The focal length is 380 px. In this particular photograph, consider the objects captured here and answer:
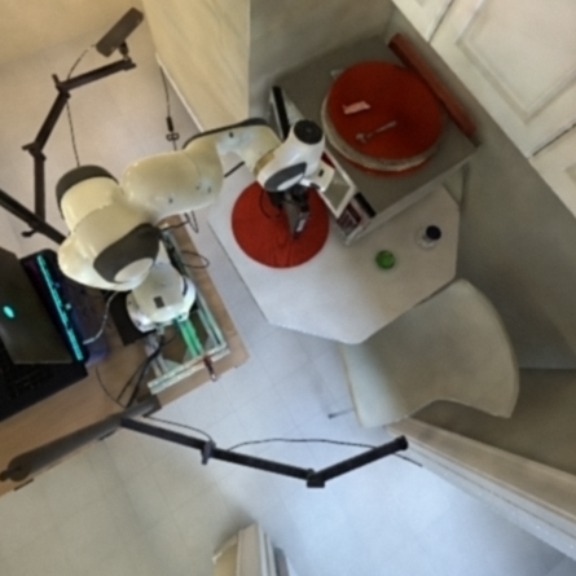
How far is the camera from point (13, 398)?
3.294ft

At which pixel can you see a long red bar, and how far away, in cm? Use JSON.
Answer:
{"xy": [458, 114], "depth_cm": 121.2}

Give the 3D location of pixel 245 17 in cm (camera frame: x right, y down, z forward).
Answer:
(-11.7, -73.7, 94.2)

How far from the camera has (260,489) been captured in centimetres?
194.8

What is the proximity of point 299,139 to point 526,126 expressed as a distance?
453 millimetres

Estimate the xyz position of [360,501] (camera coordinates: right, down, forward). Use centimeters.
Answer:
(33.9, 99.1, 198.8)

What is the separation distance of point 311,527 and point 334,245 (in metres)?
1.36

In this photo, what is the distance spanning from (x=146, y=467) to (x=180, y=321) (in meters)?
1.01

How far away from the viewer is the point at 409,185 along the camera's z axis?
1.18 metres

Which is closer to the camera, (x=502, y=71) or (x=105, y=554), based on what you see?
(x=502, y=71)

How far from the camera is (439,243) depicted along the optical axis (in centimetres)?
148.7

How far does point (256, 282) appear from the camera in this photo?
137.8 cm

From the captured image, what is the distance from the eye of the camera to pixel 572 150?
700mm

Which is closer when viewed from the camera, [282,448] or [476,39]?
[476,39]

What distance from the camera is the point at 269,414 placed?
200.8 cm

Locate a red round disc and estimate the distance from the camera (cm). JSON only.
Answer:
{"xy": [390, 92], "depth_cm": 121.5}

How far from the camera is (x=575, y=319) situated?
4.457 feet

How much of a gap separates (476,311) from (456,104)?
0.74m

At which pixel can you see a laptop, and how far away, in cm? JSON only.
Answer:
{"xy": [4, 373], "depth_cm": 101.1}

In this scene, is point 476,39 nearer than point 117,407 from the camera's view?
Yes
